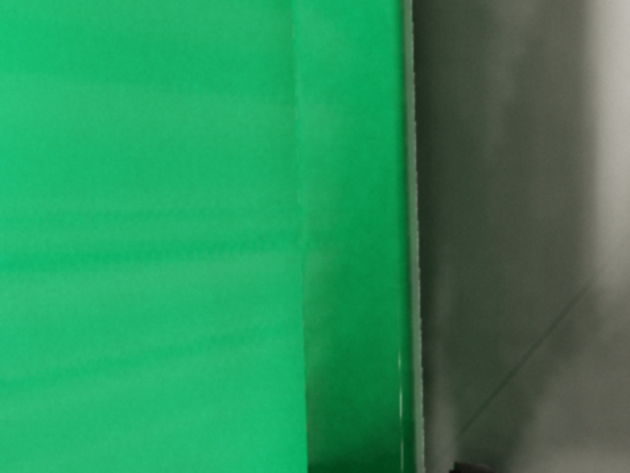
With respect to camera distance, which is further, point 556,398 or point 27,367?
point 27,367

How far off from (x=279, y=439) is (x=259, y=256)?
2.6 centimetres

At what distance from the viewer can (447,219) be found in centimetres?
13.4

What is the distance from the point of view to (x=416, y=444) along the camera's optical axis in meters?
0.101

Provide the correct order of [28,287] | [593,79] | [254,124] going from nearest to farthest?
[593,79] → [254,124] → [28,287]

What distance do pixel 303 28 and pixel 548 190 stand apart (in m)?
0.040

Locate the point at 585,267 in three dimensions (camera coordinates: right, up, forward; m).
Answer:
(0.033, -0.004, 0.124)

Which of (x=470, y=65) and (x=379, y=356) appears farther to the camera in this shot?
(x=470, y=65)

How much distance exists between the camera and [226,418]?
0.504ft

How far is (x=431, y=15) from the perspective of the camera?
0.134m

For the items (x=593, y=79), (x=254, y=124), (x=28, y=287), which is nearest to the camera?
(x=593, y=79)

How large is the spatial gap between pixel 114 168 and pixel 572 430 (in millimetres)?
82

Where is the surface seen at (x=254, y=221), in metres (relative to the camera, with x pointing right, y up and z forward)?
(-0.009, 0.002, 0.149)

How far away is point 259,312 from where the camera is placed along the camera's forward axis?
0.488 feet

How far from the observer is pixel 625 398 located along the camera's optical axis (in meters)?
0.122

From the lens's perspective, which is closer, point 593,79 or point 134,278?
point 593,79

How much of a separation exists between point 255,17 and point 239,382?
0.053 metres

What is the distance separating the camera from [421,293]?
0.137 metres

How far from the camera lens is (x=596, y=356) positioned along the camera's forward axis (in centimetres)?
12.4

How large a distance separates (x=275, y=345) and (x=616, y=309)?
4.9cm

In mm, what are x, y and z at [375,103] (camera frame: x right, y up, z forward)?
(6, 13, 100)

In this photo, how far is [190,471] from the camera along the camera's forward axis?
6.23 inches
